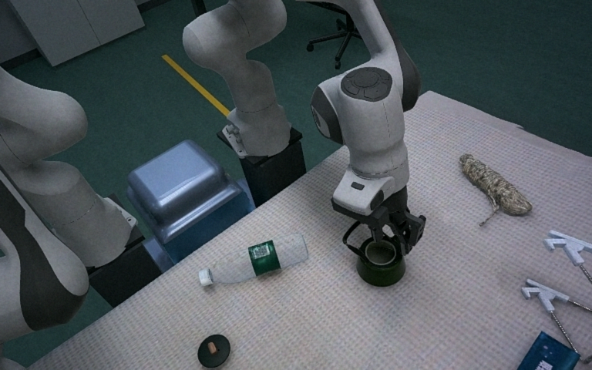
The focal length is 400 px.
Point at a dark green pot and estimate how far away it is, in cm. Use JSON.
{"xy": [381, 272], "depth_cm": 76.2}
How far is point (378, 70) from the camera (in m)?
0.547
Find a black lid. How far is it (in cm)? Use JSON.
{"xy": [215, 354], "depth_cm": 73.3}
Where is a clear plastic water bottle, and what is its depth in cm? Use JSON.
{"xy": [257, 257], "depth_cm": 81.6}
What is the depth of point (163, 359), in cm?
76.1
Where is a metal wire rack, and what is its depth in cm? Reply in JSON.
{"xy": [573, 249], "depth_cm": 61.7}
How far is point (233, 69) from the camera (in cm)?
91.7
